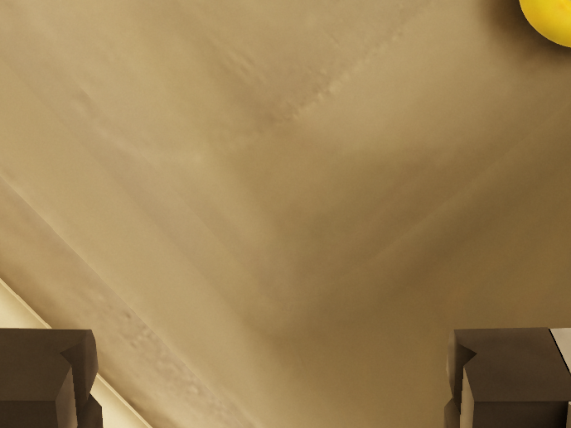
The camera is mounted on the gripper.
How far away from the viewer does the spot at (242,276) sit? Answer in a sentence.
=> The z-distance from the camera to the spot at (242,276) is 22.7 cm.
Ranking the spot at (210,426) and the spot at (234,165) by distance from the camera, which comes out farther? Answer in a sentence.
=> When the spot at (210,426) and the spot at (234,165) are compared by camera distance, the farther is the spot at (234,165).
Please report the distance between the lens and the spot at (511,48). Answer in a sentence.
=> The camera is separated from the spot at (511,48) by 22.7 cm.
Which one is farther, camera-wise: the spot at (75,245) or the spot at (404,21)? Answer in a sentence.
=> Between the spot at (75,245) and the spot at (404,21), the more distant from the lens is the spot at (404,21).
